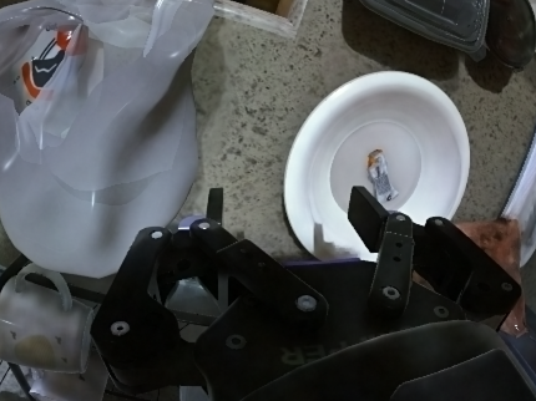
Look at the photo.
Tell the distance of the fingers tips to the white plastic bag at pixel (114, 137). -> Roughly 13.3 cm.
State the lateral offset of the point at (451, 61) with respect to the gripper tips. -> Right by 23.1 cm.
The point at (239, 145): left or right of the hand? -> Left.
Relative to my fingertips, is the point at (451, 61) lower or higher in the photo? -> Higher.
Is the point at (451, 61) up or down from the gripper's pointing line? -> Up.
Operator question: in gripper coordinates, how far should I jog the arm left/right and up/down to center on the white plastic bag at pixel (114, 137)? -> Left by 11.9 cm, then up by 2.5 cm.
